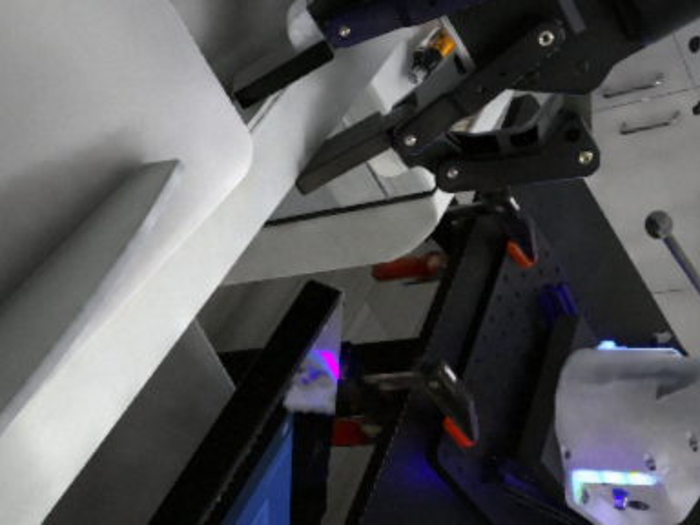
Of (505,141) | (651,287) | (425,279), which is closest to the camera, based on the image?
(505,141)

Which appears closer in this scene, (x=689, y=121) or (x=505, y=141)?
(x=505, y=141)

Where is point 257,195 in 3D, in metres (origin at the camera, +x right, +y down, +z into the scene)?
(-0.031, -0.022, 0.360)

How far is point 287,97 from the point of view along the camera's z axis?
37.1 centimetres

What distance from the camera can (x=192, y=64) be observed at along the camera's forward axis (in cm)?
25.0

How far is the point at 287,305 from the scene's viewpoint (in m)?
1.92

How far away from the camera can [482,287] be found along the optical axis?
3.392 feet

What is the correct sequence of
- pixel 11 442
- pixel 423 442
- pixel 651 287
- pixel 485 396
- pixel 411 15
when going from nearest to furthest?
pixel 11 442
pixel 411 15
pixel 423 442
pixel 485 396
pixel 651 287

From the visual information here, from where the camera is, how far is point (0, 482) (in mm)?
270

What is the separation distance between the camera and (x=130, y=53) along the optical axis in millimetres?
238

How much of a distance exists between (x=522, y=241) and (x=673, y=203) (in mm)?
1053

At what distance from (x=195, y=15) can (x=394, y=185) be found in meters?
0.21

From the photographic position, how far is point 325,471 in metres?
0.48

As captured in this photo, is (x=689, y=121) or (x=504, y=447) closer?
(x=504, y=447)

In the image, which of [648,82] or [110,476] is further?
[648,82]

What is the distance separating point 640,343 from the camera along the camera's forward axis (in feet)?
4.27

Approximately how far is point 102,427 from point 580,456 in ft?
2.48

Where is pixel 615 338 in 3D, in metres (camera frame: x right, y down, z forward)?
(0.312, 0.089, 1.249)

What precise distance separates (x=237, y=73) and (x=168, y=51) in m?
0.14

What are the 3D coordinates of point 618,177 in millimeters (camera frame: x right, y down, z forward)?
(509, -160, 2010)

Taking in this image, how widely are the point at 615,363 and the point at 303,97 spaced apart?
69.6 centimetres

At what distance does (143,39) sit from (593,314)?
100.1 centimetres

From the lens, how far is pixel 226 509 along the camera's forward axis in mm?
350
